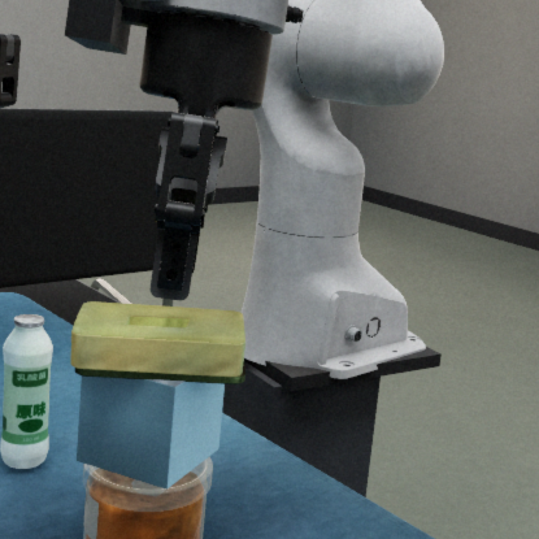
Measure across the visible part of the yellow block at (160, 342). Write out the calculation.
Real span ≈ 10.7 cm
Edges: (71, 338), (245, 347)
Apparent span = √((245 - 71)² + (347 - 338)²) = 174 px
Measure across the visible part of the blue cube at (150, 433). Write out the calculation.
Real span ≈ 9.6 cm
Edges: (78, 429), (219, 437)
Apparent span = √((219 - 78)² + (437 - 429)²) = 141 px
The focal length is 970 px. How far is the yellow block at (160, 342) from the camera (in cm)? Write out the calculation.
Depth = focal length · real span / apparent span = 970 · 10.7 / 174 = 59.6 cm
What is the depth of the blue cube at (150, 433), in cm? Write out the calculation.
Depth = focal length · real span / apparent span = 970 · 9.6 / 141 = 66.0 cm
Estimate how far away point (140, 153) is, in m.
1.734
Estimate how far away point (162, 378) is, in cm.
61.4
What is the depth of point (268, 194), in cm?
101.1
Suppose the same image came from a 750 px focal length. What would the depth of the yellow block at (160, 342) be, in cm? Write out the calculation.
Depth = focal length · real span / apparent span = 750 · 10.7 / 174 = 46.1 cm
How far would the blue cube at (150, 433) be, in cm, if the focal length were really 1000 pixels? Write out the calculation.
Depth = focal length · real span / apparent span = 1000 · 9.6 / 141 = 68.1 cm
